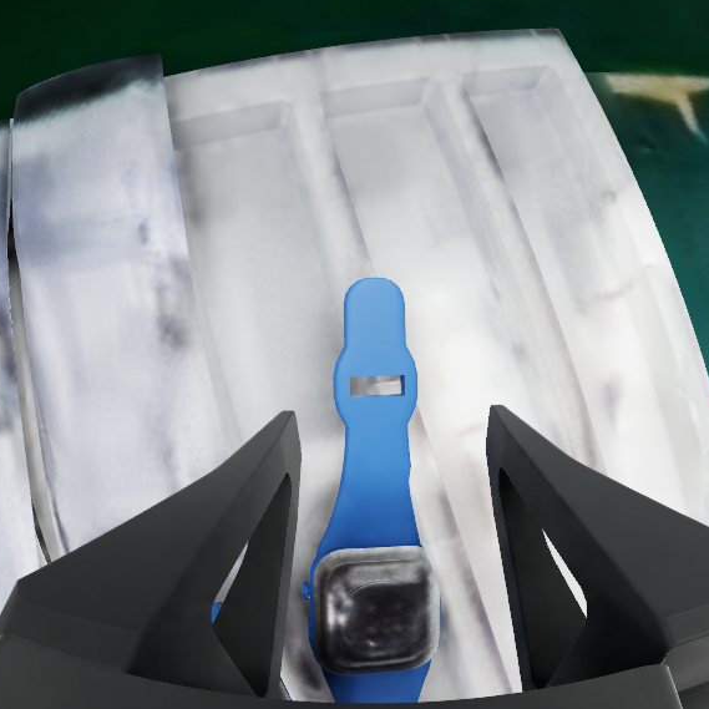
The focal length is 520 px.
deeper of the whitish packaging near (95, 190) and the blue strap watch near (364, 536): the blue strap watch
Euclidean distance the spot at pixel (371, 236) to the whitish packaging near (95, 190): 96 mm
the spot at pixel (251, 585) depth value: 97 mm
Distance (the spot at pixel (437, 611), the blue strap watch near (364, 536)): 37 mm
distant one of the spot at pixel (275, 507), the spot at pixel (371, 236): the spot at pixel (371, 236)
depth to the spot at pixel (568, 61): 185 mm
